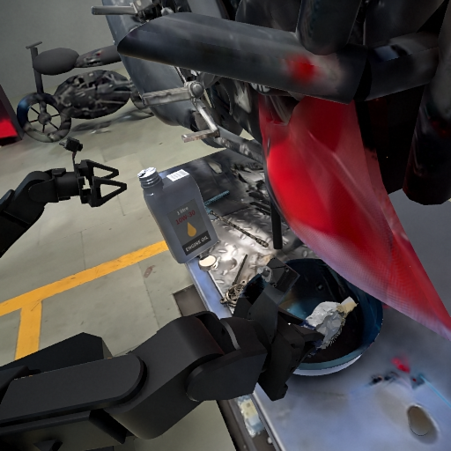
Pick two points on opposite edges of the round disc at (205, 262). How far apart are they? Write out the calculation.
Real size ~ 4.4 cm
Edge pixels: (198, 262), (217, 262)
Size in pixels = 217 - 198 = 19 px
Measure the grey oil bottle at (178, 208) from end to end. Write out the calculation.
Real size ~ 19.8 cm
Edge pixels: (163, 178), (201, 253)
Size in pixels = sqrt((201 - 163)**2 + (253 - 178)**2) = 84 px
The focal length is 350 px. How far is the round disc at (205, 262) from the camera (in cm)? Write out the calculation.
Depth = focal length * real size / size in pixels = 350 * 4.4 / 19 = 81.1 cm
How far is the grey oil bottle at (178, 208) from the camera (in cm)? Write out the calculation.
Depth = focal length * real size / size in pixels = 350 * 19.8 / 84 = 82.5 cm
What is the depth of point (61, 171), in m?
0.78
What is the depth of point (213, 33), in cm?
25.9
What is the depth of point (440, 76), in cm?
26.1
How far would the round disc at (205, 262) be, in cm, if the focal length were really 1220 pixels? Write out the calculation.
Depth = focal length * real size / size in pixels = 1220 * 4.4 / 19 = 282.5 cm
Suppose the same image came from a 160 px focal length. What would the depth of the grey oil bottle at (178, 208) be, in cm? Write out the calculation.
Depth = focal length * real size / size in pixels = 160 * 19.8 / 84 = 37.7 cm
